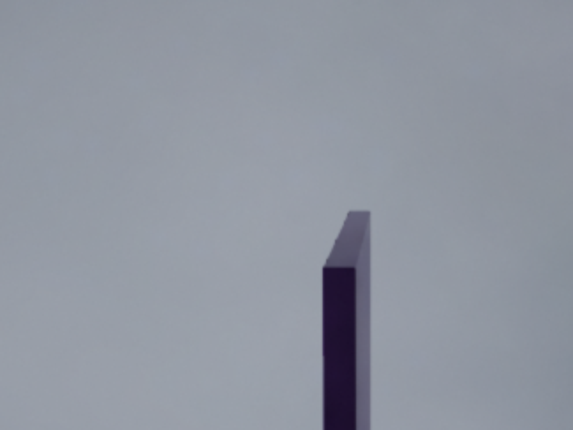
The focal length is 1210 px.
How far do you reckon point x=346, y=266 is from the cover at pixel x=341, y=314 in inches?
~0.3 in
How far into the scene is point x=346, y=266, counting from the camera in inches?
Roughly 7.1 in from the viewpoint.
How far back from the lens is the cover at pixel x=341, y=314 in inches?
Roughly 7.1 in from the viewpoint.
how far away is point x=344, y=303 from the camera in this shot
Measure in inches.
About 7.1 in.
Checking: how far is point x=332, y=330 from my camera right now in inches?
The camera is 7.2 in from point x=332, y=330.
